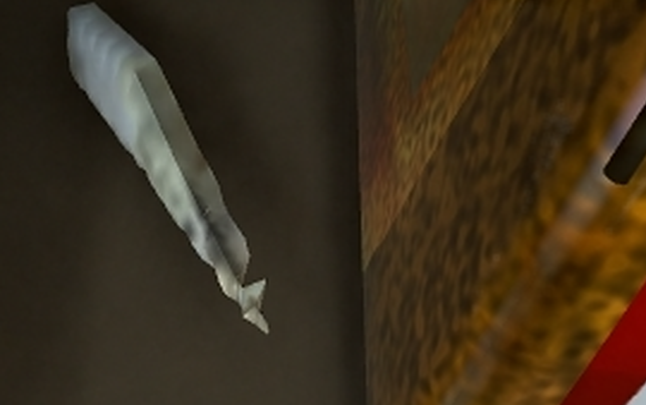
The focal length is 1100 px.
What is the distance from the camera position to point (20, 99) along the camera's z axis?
16.7 centimetres

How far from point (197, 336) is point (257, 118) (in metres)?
0.042

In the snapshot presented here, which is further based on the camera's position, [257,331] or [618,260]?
[257,331]

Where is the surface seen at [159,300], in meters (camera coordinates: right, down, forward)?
(-0.023, 0.014, 0.152)

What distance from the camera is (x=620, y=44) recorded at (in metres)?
0.093

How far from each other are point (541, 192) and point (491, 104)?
0.018 m

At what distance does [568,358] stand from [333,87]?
8.6cm

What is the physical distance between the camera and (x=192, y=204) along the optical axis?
0.135 meters

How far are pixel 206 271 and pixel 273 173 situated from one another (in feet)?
0.072

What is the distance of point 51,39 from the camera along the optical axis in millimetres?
176

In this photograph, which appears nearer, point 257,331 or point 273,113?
point 257,331

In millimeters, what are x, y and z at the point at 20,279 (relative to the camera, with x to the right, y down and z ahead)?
(-41, 10, 148)

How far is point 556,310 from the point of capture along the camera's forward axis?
4.12 inches

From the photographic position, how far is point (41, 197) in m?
0.157

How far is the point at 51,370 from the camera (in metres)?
0.141

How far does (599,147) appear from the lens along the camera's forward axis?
0.095 meters

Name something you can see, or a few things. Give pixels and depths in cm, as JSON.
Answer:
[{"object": "crumpled wrapper", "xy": [192, 188], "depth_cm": 13.6}]
